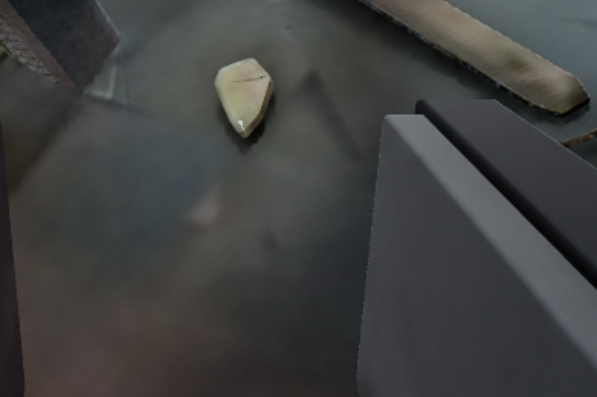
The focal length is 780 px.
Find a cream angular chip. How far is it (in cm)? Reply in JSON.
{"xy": [242, 86], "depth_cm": 23.4}
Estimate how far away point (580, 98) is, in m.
0.196
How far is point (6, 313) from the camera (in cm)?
6.3
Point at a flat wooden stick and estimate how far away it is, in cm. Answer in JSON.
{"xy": [513, 74], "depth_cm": 20.6}
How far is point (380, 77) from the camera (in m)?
0.227
